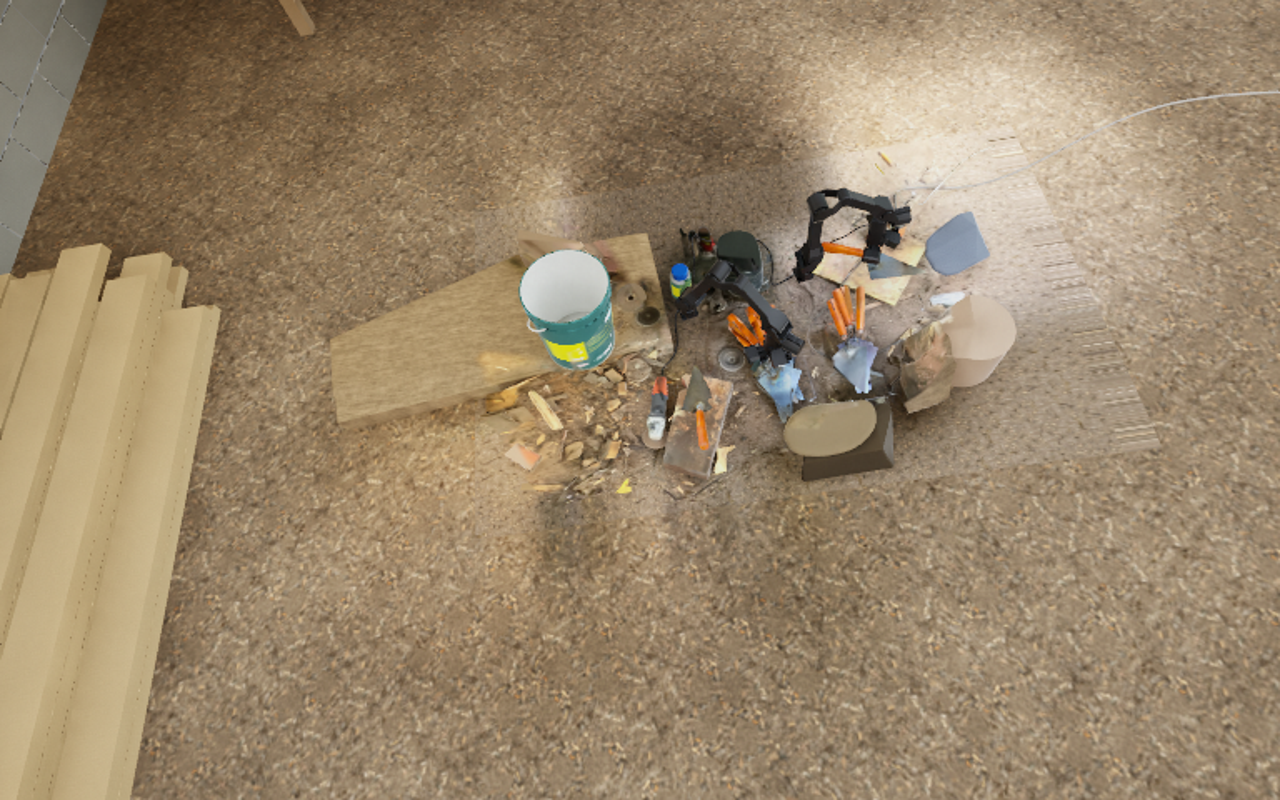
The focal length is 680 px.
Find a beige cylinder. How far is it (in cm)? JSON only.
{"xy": [975, 344], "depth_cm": 223.7}
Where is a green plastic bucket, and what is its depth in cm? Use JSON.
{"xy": [572, 287], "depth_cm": 247.7}
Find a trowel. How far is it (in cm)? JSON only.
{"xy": [784, 379], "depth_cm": 245.7}
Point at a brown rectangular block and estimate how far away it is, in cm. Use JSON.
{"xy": [685, 445], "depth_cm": 236.3}
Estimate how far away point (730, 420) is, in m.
2.460
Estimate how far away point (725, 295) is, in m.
2.698
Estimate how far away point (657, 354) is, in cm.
258.9
